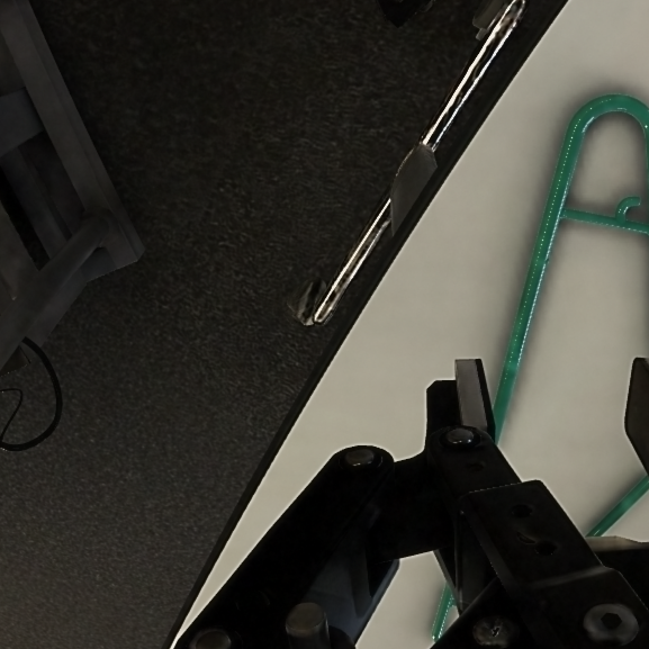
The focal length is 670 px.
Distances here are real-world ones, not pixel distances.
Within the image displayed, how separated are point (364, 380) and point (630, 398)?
8.38 inches

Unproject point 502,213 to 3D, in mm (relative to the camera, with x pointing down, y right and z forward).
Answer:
(-54, 82, 307)

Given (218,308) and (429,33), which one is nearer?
(429,33)

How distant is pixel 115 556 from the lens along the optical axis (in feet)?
5.087

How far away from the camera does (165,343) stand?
1.232 metres

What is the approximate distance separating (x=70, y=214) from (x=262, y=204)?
317 mm

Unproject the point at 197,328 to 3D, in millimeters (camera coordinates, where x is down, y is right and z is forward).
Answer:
(5, -232, 1213)

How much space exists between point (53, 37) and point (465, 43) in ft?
2.083

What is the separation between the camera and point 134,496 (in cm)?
143.9

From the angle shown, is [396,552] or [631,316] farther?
[631,316]

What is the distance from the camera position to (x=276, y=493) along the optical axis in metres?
0.406

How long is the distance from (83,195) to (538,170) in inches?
34.07

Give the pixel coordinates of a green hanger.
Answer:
(547,230)

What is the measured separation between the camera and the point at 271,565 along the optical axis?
0.091 m

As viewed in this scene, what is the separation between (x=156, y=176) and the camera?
1071 millimetres

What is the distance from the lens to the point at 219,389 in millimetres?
1278

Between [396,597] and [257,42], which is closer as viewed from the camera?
[396,597]

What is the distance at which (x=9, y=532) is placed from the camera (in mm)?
1535
